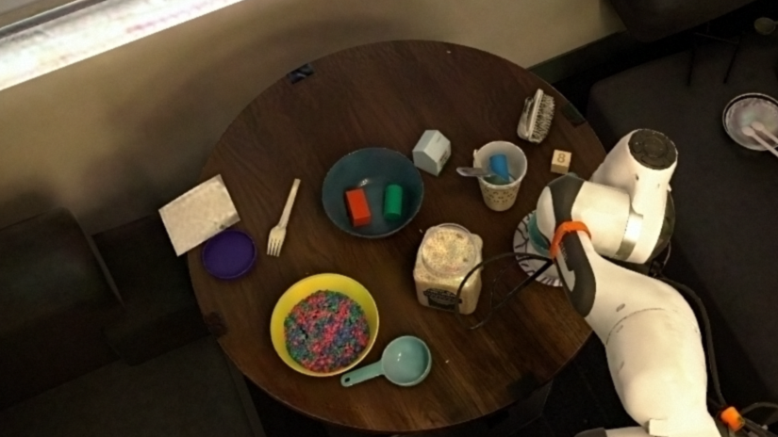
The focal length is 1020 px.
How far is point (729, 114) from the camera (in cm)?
265.0
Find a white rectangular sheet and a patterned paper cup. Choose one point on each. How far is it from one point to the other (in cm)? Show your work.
White rectangular sheet: at (219, 214), depth ≈ 181.9 cm
Patterned paper cup: at (499, 201), depth ≈ 175.0 cm
Offset across the image ≈ 49.5 cm
Depth offset = 181.9 - 175.0 = 6.9 cm
Distance = √(offset across the image² + depth offset²) = √(49.5² + 6.9²) = 50.0 cm
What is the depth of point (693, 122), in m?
2.676
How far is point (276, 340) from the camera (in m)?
1.641
